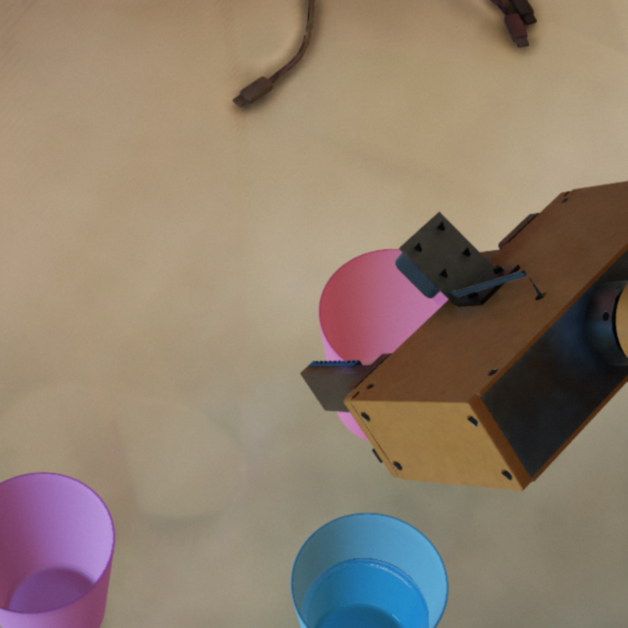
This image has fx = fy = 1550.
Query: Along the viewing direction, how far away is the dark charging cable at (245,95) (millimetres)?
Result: 1026
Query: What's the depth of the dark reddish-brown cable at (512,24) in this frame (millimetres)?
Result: 1070
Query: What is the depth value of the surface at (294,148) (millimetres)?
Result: 1010
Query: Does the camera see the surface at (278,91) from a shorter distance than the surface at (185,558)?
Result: no
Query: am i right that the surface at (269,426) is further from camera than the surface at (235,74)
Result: no
